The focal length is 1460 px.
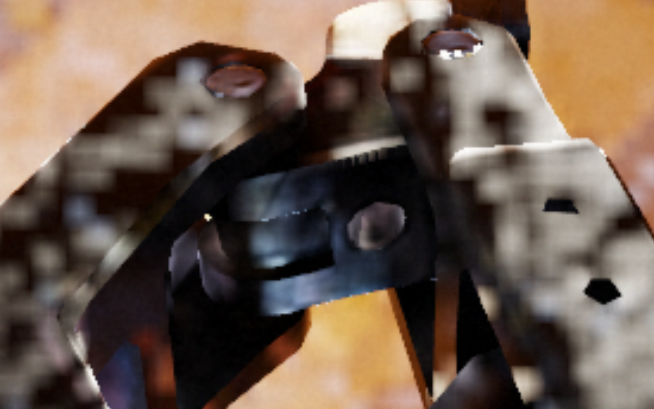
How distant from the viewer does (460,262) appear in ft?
0.340

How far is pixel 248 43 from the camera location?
0.219 m

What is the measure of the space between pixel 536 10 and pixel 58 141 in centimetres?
7.5

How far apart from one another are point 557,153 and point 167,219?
29mm

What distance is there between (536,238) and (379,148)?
0.029 metres

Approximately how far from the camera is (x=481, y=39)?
0.125m

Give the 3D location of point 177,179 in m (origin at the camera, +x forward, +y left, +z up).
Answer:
(0.109, 0.011, 0.002)

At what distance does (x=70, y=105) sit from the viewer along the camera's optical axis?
0.223 m

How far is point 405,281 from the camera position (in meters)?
0.131

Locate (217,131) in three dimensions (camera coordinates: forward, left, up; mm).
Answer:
(114, 8, 6)

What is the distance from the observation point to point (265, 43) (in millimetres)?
219

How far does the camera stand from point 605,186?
10.0 cm

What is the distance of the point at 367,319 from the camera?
0.237 meters

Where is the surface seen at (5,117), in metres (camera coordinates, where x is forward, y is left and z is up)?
(0.224, 0.048, 0.013)

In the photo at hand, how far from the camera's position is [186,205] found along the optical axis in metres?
0.109
